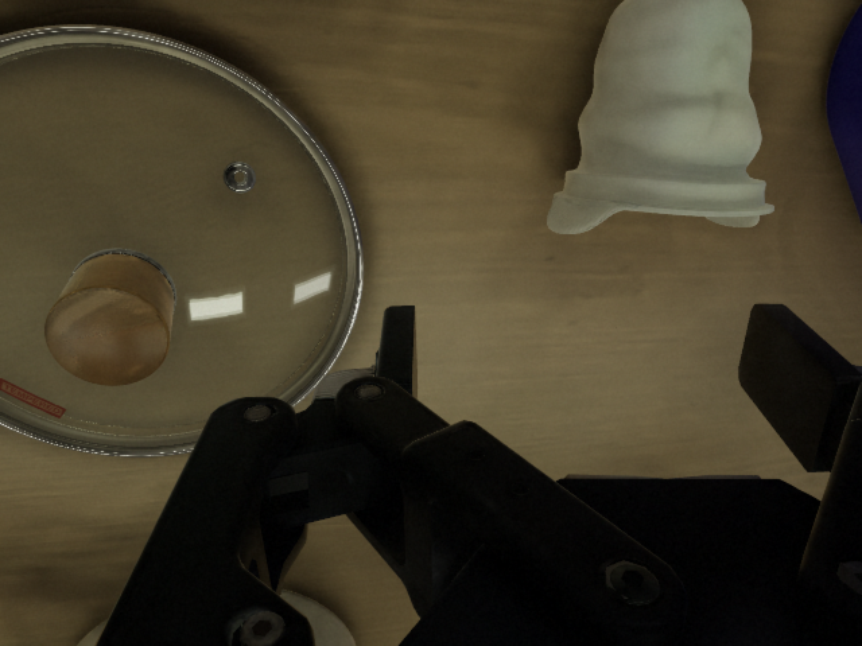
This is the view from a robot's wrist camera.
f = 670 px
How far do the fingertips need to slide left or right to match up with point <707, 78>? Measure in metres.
Right by 0.050 metres
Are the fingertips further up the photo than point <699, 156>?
No
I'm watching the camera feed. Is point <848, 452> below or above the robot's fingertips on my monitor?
Below
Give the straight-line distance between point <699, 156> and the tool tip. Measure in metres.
0.085 metres
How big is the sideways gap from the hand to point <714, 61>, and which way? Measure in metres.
Right by 0.052 metres
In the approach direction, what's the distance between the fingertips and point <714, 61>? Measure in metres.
0.072 metres
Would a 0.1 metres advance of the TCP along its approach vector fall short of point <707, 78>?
No
